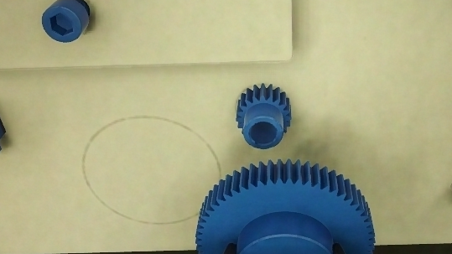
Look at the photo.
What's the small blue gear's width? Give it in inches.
Something like 0.9 inches.
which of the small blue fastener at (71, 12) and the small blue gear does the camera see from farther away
The small blue gear, by depth.
